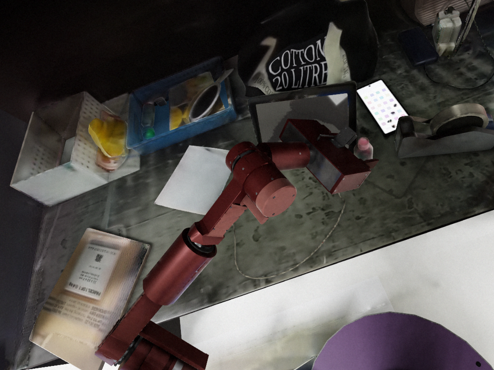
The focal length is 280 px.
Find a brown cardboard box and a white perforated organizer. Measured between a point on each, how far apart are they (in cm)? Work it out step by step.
Brown cardboard box: at (95, 259), depth ≈ 73.0 cm
White perforated organizer: at (80, 159), depth ≈ 77.5 cm
Offset across the image ≈ 27.4 cm
Depth offset = 77.5 − 73.0 = 4.5 cm
Straight-line distance = √(offset across the image² + depth offset²) = √(27.4² + 4.5²) = 27.8 cm
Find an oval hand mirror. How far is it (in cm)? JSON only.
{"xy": [214, 92], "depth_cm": 82.2}
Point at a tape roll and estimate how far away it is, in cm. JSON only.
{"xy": [457, 121], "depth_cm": 54.8}
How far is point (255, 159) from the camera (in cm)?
36.3
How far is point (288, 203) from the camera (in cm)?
37.0
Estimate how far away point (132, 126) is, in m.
0.864
